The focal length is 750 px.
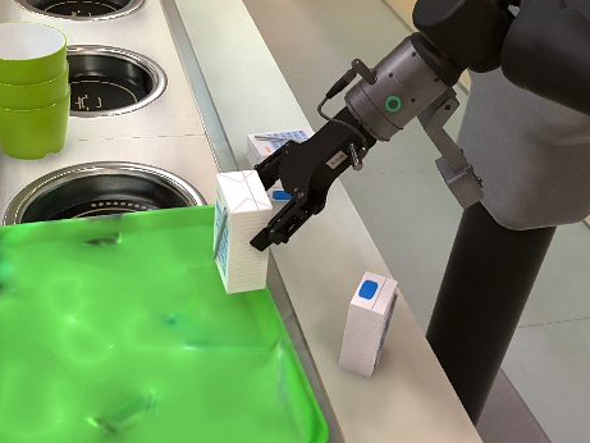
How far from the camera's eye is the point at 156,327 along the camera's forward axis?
2.460 feet

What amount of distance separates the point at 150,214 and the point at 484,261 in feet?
1.553

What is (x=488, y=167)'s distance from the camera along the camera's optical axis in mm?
962

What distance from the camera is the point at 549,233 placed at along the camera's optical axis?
1.020 meters

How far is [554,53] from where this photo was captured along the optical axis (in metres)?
0.534

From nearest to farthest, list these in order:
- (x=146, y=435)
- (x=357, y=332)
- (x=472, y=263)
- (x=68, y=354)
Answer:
(x=146, y=435)
(x=68, y=354)
(x=357, y=332)
(x=472, y=263)

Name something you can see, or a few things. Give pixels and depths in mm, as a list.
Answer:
- black burner [95,94]: 1197 mm
- milk carton [233,215]: 675 mm

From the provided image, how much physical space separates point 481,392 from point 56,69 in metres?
0.809

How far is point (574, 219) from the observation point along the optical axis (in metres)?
0.973

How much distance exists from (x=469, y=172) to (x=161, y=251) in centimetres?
35.1

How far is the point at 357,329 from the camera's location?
0.845m

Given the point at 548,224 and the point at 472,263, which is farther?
the point at 472,263

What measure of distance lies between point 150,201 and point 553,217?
1.712 ft

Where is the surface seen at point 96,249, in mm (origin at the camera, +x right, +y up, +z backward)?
(-221, -31, -834)

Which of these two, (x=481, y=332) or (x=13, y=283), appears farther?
(x=481, y=332)

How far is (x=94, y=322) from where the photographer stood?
0.746 meters

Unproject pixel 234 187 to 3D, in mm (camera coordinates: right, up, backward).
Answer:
(-56, 32, -702)

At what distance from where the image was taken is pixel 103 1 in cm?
149.1
